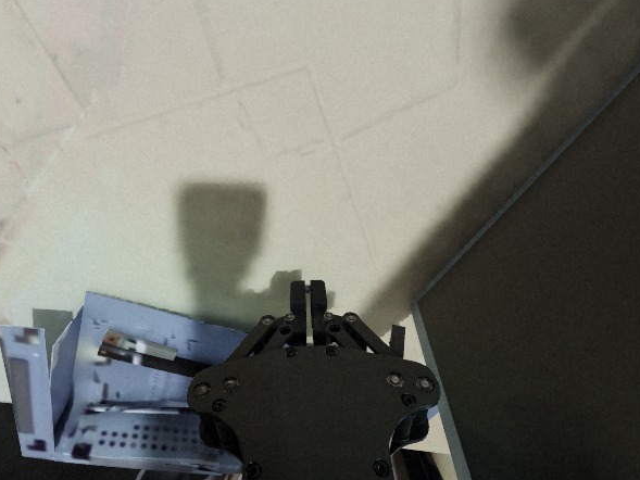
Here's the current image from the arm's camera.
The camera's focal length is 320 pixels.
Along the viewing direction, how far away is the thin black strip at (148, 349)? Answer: 8.4 inches
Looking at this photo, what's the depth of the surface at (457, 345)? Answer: 7.2 inches
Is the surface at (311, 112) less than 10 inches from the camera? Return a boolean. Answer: true
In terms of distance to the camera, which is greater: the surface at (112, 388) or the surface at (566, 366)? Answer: the surface at (112, 388)
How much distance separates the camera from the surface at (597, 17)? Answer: 6.6 inches
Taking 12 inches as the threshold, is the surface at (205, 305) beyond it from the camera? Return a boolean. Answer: false
